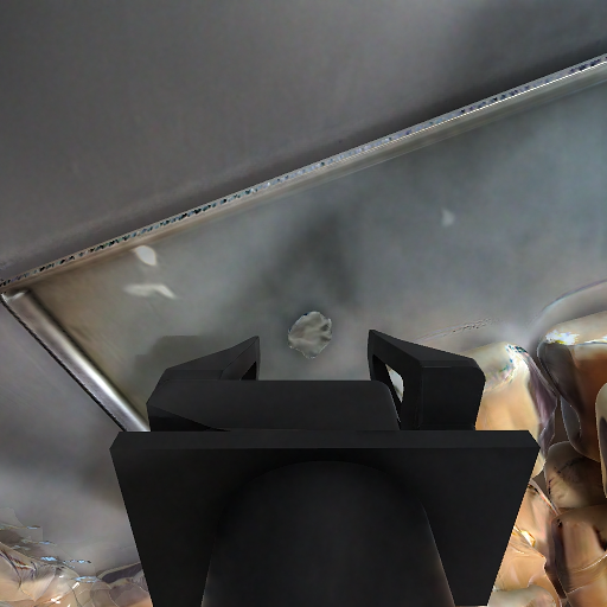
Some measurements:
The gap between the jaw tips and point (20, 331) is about six inches.
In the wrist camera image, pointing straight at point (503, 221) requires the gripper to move up.
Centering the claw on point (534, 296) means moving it four inches right and one inch up.
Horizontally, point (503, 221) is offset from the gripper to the right.
